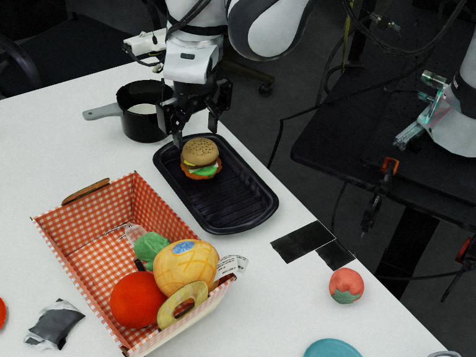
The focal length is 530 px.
Set the gripper width for the round red toy located at (341, 290): how wide is it? A rough figure will do. Answer in a sentence.
Answer: A grasp on the round red toy located at (341, 290) requires a jaw opening of about 5 cm.
What does the toy hamburger located at (201, 150) measure across? A rough figure will do. Answer in a sentence.
Answer: The toy hamburger located at (201, 150) has a width of 8 cm.
Which is nearer to us in this shot, the orange pineapple plush located at (187, 258) or the swivel chair located at (235, 66)? Answer in a sentence.
Answer: For the orange pineapple plush located at (187, 258) versus the swivel chair located at (235, 66), closer to the camera is the orange pineapple plush.
